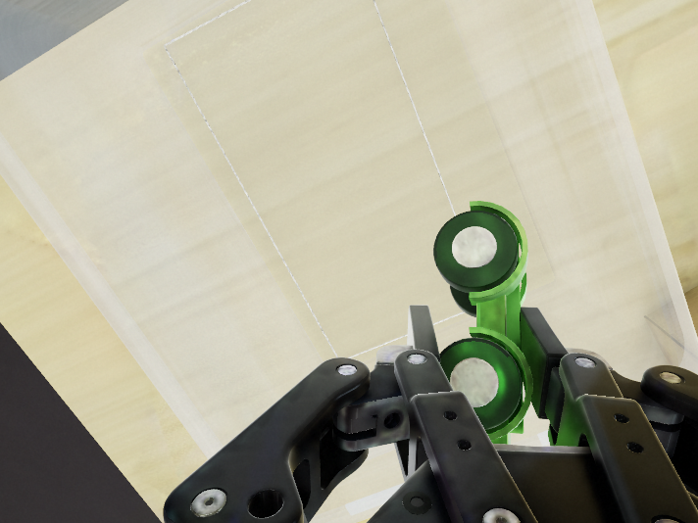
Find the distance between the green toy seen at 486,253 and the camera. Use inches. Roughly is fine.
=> approx. 6 inches
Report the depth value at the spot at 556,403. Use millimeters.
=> approx. 123 millimeters
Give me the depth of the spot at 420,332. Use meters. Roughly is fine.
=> approx. 0.14 meters
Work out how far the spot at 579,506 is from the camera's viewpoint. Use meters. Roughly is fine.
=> approx. 0.08 meters
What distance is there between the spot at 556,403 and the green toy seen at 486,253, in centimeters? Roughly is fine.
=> approx. 5 centimeters
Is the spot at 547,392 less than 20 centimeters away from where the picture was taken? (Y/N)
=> Y
